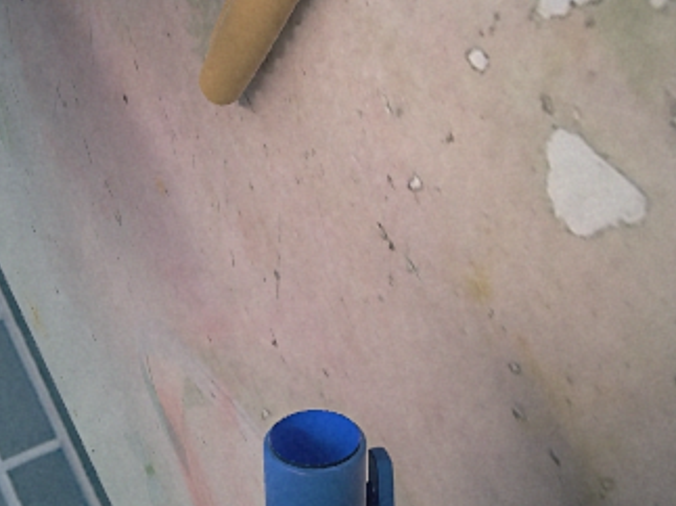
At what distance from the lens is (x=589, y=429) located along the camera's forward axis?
175mm

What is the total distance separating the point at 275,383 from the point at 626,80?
17.5cm

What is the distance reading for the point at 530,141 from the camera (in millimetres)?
162

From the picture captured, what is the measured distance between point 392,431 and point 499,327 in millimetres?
62

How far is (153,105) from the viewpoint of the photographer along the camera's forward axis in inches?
11.63

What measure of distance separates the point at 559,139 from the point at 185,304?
7.98 inches

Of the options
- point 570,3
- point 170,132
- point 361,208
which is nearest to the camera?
point 570,3

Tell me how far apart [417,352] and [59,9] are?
0.208 m

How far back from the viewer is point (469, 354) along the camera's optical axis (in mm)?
198

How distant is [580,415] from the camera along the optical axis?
175 mm

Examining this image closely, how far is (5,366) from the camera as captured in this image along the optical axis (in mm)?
573

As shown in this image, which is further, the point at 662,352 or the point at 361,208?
the point at 361,208

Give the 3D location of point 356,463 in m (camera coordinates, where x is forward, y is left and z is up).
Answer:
(0.113, -0.002, -0.026)

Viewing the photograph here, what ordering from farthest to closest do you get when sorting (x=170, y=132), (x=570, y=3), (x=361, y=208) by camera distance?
(x=170, y=132) > (x=361, y=208) > (x=570, y=3)

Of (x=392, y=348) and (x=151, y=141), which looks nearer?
(x=392, y=348)

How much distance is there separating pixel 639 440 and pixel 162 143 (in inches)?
7.44

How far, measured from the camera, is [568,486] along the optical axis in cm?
18.6

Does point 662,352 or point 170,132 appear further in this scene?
point 170,132

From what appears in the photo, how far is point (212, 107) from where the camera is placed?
26.1 centimetres

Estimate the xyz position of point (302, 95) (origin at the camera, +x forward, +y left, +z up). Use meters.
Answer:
(0.219, 0.009, 0.038)

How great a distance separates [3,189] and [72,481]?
0.601 feet

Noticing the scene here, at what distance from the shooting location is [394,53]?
0.185 metres

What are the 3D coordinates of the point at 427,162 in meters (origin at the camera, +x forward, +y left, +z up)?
(0.188, -0.018, 0.019)
